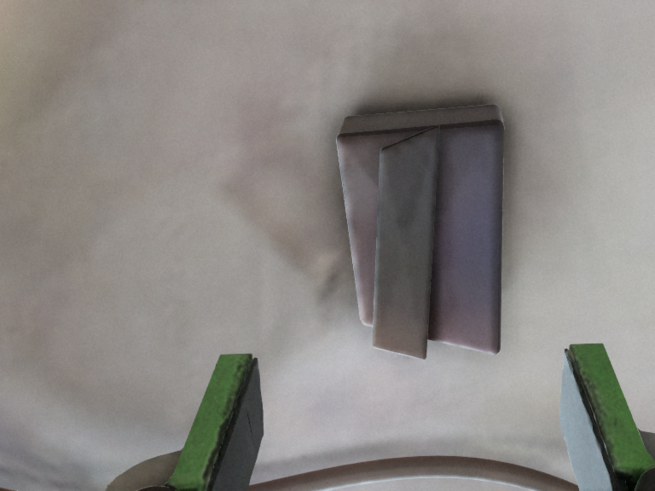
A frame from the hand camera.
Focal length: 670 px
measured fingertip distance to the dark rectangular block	5 centimetres
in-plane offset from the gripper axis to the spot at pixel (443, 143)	right by 1 centimetre, then up by 4 centimetres
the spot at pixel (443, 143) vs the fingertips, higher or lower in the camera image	higher
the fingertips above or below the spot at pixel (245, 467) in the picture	above
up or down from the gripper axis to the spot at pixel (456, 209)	up
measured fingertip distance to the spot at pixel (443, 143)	7 centimetres
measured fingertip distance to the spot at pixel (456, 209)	6 centimetres
